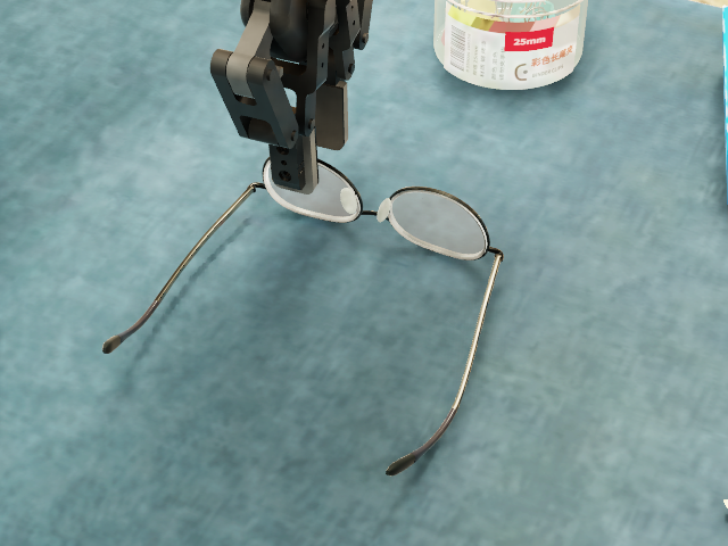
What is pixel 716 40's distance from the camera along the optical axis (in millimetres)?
794

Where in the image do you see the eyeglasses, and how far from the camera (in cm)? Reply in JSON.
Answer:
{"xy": [338, 193], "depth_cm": 65.9}

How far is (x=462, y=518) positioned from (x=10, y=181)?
32.2 cm

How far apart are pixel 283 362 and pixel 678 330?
186 millimetres

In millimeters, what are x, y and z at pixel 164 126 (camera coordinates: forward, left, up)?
(740, 113, 83)

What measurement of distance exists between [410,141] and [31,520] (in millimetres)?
301

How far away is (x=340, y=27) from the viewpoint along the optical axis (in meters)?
0.60

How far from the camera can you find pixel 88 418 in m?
0.58

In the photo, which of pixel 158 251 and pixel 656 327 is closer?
pixel 656 327

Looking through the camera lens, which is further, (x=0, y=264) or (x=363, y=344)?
(x=0, y=264)

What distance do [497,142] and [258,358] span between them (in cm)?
20.2

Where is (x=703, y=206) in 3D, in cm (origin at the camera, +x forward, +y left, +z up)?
(68.2, -17.7, 3.5)

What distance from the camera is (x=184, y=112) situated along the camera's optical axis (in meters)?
0.75

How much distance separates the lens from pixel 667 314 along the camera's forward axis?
625 millimetres

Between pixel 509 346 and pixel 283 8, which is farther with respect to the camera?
pixel 509 346

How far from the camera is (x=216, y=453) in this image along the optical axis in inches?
22.39

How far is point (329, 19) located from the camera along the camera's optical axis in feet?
1.85

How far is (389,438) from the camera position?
22.55 inches
